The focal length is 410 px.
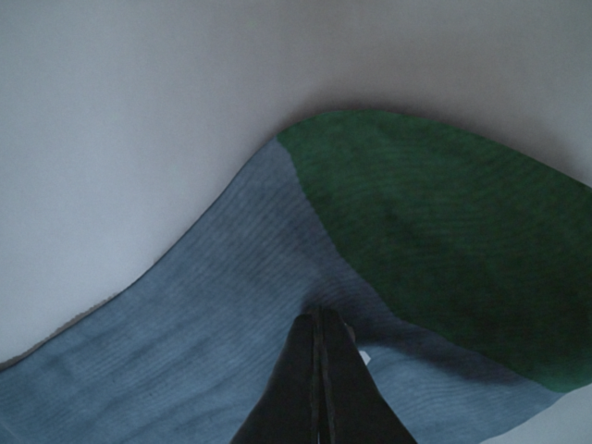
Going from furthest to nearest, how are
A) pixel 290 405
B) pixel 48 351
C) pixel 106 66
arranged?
1. pixel 48 351
2. pixel 106 66
3. pixel 290 405

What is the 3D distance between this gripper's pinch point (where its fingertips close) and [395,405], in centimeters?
3.1

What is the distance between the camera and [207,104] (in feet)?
0.27

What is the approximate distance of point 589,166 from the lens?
0.250 ft

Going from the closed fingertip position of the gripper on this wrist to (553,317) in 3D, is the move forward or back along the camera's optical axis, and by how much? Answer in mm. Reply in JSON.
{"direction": "back", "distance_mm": 36}

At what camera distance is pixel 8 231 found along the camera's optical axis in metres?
0.10

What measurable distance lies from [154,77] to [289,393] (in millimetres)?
65

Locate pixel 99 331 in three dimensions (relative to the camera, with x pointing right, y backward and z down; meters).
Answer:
(-0.052, -0.109, 0.029)

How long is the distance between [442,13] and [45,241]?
0.10 metres

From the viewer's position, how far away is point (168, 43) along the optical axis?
79 millimetres

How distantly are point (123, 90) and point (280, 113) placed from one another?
0.107ft

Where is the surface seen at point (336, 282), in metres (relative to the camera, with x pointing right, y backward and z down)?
(0.009, -0.091, 0.014)

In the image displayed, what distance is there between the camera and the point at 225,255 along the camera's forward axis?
0.09 metres

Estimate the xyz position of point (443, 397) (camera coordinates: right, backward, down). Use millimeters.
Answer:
(36, -98, 43)

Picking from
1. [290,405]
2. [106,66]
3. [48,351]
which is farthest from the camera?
[48,351]

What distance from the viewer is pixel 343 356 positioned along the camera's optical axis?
7.4cm

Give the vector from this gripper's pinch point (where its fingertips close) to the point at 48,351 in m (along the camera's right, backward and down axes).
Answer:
(-0.074, -0.016, 0.009)

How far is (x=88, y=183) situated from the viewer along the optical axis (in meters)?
0.09

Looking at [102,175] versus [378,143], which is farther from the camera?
[102,175]

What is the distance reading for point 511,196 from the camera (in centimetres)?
5.8

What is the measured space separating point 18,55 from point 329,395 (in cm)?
8.9

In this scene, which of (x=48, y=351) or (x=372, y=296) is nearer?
(x=372, y=296)

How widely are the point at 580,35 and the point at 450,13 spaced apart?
0.02 metres

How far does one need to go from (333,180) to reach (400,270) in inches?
0.82

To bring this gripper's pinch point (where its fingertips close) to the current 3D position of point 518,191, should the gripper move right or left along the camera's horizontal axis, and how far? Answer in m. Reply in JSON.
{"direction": "right", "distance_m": 0.027}

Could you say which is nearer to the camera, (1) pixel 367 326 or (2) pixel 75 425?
(1) pixel 367 326

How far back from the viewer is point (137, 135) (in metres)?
0.09
